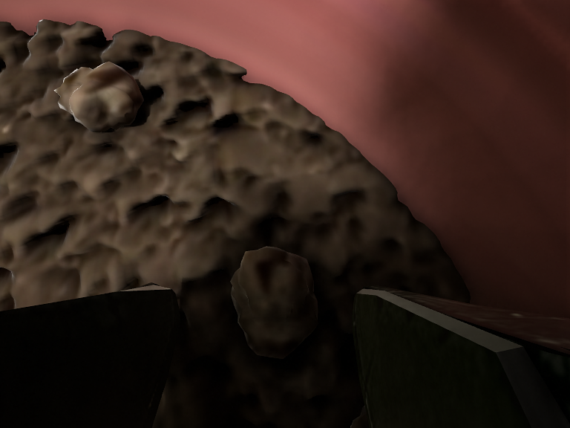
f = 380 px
The gap between the jaw tips and the surface at column 140, row 16 is about eighty-nine millimetres.
The surface at column 341, row 218 is positioned to the gripper's right.
The surface at column 103, row 35 lies to the gripper's left.
The surface at column 341, row 218 lies ahead of the gripper tips, along the gripper axis, by twenty-three millimetres.
